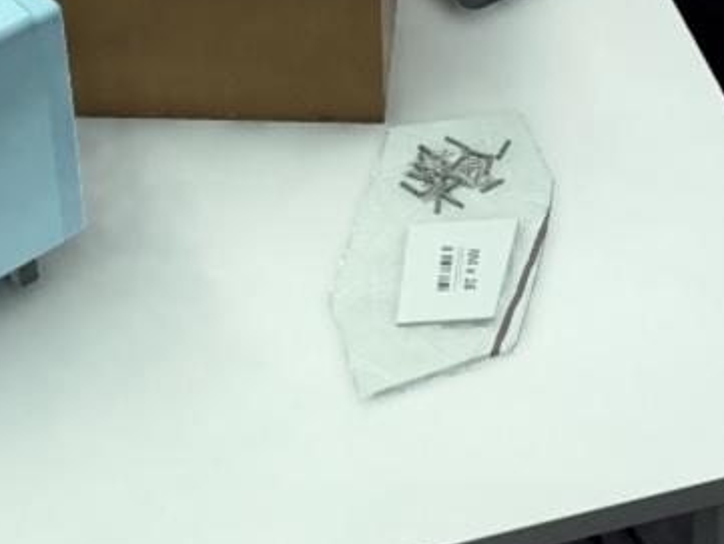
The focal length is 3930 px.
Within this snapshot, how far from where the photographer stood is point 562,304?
2316 millimetres

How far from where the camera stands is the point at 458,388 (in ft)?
7.45

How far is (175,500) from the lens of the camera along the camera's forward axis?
2.22 meters

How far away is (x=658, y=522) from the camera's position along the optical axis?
3.21 meters

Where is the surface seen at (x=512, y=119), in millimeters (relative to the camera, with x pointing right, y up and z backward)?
(93, 94, -2427)

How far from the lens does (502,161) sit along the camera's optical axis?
7.878 feet

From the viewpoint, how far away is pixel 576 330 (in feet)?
7.55

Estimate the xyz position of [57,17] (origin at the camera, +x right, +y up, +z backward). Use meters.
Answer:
(-0.172, 0.143, -2.214)

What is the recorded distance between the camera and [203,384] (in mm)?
2281

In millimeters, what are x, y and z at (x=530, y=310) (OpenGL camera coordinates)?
(99, -22, -2314)

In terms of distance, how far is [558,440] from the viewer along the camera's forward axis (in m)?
2.24

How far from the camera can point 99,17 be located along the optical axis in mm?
2391
